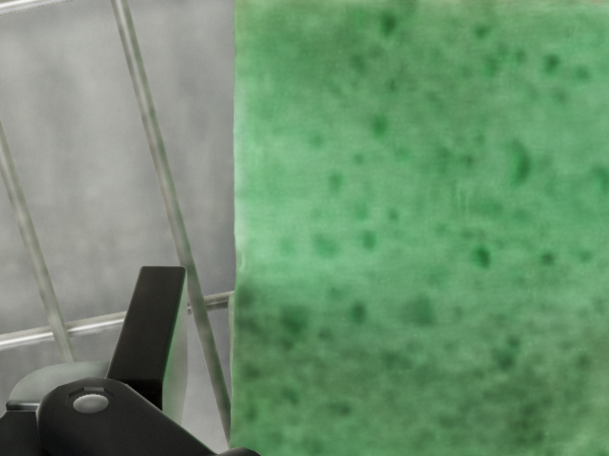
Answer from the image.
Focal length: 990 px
In camera coordinates, pixel [513, 162] has a depth of 0.160 m.
The distance between the lens and pixel [382, 372] is 0.173 m.
The z-distance from the camera to pixel [311, 229] is 0.163 m.
Of pixel [183, 312] and pixel [460, 367], the more distant from the viewpoint is pixel [460, 367].
The additional distance from the camera to pixel [63, 355], beyond pixel [451, 182], is 0.026 m.
Measured point to point, pixel [311, 229] and pixel [63, 355] are 0.058 m apart.
